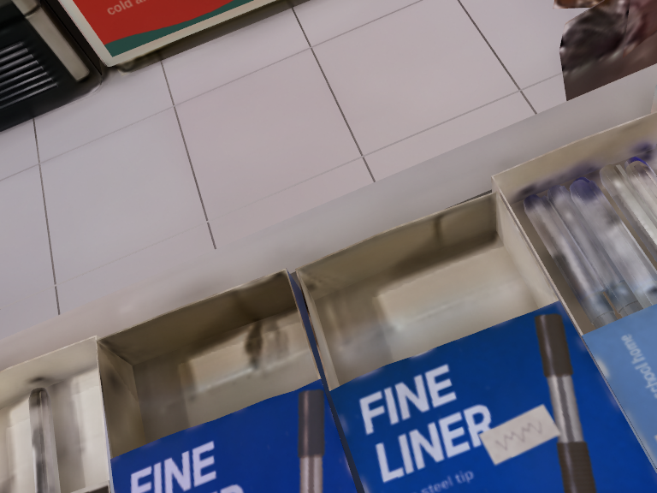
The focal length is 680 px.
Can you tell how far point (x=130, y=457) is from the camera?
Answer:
0.222 meters.
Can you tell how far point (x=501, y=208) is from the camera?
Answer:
0.240 meters.
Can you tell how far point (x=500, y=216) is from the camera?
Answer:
0.246 meters.
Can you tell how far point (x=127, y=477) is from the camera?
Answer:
0.219 meters.
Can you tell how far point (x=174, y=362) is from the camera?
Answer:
0.265 meters.
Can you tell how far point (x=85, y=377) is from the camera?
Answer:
0.272 meters.
